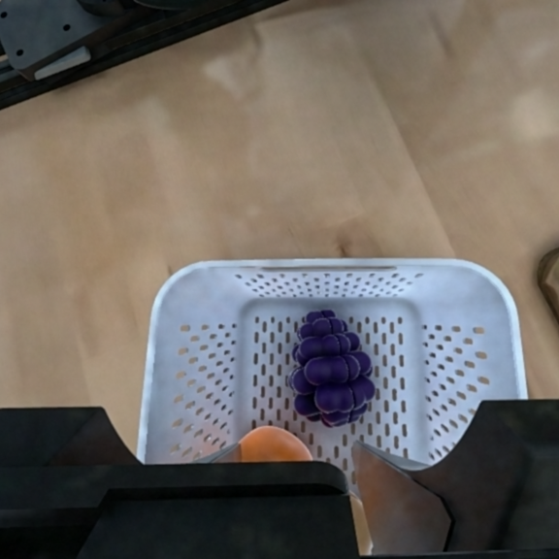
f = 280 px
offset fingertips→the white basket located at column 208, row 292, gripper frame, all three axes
left: 4.7 centimetres, then up: 7.3 centimetres, then forward: 3.4 centimetres
